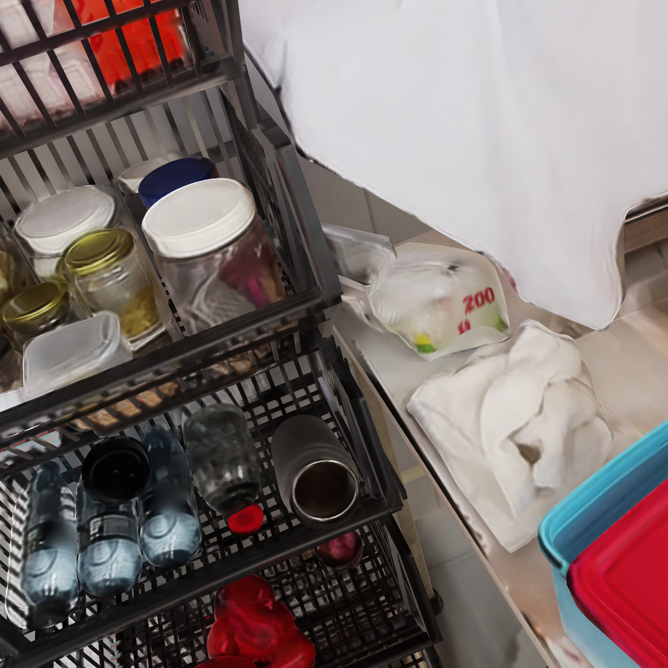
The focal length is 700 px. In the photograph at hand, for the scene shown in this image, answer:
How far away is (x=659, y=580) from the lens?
1.137ft

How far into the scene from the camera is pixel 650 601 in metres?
0.340

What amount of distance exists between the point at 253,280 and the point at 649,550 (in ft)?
1.039

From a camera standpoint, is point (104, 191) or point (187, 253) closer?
point (187, 253)

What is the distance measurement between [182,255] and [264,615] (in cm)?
53.9

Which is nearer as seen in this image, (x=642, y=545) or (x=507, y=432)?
(x=642, y=545)

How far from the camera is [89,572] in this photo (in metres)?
0.703

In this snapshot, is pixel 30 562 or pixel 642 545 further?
pixel 30 562

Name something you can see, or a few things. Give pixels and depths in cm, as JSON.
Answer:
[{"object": "translucent packet", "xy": [410, 302], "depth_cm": 65.5}, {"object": "crumpled white cloth", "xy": [507, 399], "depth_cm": 51.7}, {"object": "water bottle", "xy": [170, 486], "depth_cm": 75.9}]

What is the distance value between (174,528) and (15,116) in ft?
1.458

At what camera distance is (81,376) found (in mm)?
491

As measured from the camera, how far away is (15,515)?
30.75 inches

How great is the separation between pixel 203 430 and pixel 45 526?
196 millimetres

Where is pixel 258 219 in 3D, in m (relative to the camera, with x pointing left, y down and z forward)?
(0.057, -0.087, 0.533)

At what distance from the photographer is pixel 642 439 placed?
0.417 metres

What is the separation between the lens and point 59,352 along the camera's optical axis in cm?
51.0

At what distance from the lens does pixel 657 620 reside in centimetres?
33.3

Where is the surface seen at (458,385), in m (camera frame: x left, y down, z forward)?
(-0.099, 0.041, 0.558)
